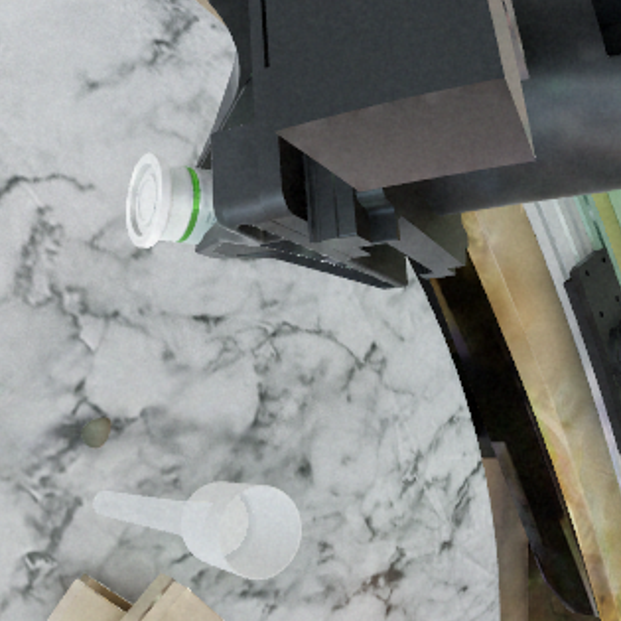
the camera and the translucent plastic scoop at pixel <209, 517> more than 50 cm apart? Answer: no
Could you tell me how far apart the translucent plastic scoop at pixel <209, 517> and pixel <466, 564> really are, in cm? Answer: about 22.8 cm
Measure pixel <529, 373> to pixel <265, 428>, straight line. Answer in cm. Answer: about 31.3 cm
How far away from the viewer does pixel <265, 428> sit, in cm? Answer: about 35.5 cm
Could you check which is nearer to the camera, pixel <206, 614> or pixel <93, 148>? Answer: pixel <206, 614>
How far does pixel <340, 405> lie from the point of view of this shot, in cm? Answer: about 38.7 cm
